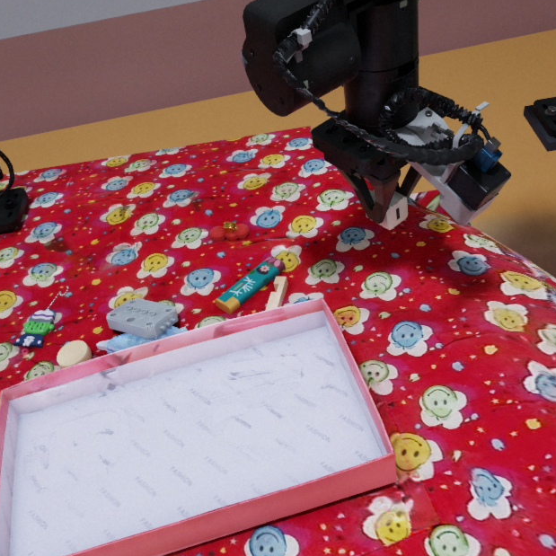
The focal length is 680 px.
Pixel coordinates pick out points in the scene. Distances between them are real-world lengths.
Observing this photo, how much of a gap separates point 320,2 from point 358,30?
0.06 meters

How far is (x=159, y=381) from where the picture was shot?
1.952ft

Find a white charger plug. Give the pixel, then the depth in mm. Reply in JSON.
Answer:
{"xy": [399, 212], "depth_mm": 599}

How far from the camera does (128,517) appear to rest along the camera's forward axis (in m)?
0.50

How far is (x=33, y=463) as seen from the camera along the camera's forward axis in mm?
547

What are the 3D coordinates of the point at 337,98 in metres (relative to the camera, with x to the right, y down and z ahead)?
(0.150, -0.455, 1.718)

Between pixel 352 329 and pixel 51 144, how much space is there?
133.4cm

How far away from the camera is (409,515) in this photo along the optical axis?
1.568 feet

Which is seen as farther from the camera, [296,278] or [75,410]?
[296,278]

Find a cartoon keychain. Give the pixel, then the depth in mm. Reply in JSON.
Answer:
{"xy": [38, 327], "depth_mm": 663}

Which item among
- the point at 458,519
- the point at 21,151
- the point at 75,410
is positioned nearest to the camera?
the point at 458,519

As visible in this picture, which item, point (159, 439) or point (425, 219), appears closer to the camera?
point (159, 439)

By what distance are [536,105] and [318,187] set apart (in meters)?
0.28

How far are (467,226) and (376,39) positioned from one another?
0.33 m

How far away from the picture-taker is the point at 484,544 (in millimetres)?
457

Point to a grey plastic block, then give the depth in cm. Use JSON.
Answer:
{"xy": [153, 316], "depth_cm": 63.0}

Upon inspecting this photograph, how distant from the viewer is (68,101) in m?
1.86

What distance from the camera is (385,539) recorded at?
1.536ft

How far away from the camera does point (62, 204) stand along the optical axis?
833 millimetres

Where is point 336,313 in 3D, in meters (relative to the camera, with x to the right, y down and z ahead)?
(0.054, 0.032, 0.630)
